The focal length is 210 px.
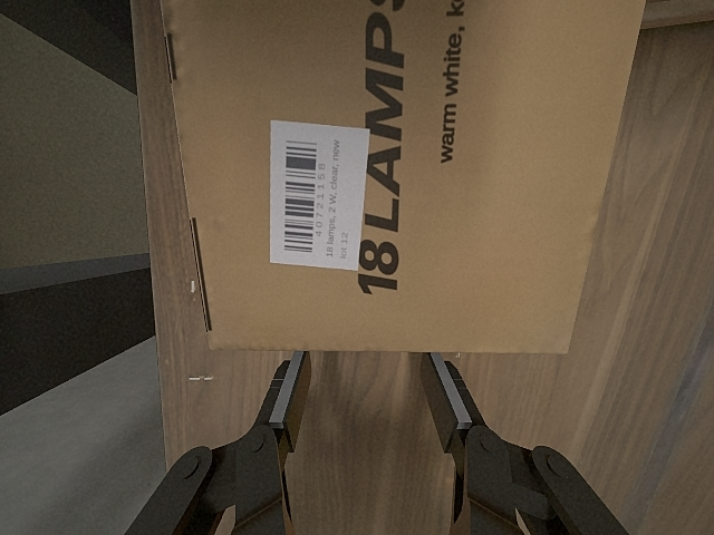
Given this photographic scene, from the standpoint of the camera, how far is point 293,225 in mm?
77

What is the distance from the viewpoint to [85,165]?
97.2 centimetres

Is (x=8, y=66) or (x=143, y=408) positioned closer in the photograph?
(x=143, y=408)

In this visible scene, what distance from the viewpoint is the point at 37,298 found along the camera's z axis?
0.844ft

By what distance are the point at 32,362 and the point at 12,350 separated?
2.7cm

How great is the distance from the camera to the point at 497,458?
0.219 ft

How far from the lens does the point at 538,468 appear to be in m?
0.06

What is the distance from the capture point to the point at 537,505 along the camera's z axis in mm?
66

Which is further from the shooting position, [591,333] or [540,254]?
[591,333]

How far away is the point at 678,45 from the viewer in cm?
14.0

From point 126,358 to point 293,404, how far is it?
54.25 inches

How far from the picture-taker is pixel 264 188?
0.244 ft

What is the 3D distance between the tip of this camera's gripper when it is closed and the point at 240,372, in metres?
0.14

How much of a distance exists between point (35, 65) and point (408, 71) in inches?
72.26

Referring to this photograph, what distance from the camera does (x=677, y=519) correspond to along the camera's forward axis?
0.700 feet

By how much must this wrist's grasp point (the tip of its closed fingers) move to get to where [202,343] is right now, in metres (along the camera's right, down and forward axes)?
(-0.140, 0.015, 0.067)

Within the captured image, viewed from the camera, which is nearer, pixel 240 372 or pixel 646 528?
pixel 240 372

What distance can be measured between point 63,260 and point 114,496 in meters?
1.22

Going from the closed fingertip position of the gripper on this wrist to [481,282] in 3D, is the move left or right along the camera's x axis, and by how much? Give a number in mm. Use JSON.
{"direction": "right", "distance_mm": 43}

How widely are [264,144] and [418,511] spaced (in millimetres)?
340

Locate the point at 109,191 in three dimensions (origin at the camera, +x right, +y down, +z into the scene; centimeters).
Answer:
(-118.4, -36.6, 99.2)

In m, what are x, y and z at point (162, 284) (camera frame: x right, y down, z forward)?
(-0.162, 0.014, 0.172)

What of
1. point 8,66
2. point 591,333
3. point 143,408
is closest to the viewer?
point 591,333

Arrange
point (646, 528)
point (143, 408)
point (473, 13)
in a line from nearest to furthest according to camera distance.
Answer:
point (473, 13) < point (646, 528) < point (143, 408)

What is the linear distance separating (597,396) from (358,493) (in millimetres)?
245

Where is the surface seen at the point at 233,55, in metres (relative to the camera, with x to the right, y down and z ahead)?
(-0.040, -0.069, 0.067)

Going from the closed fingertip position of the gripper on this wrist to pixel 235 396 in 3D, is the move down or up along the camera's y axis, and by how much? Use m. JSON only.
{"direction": "down", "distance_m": 0.066}
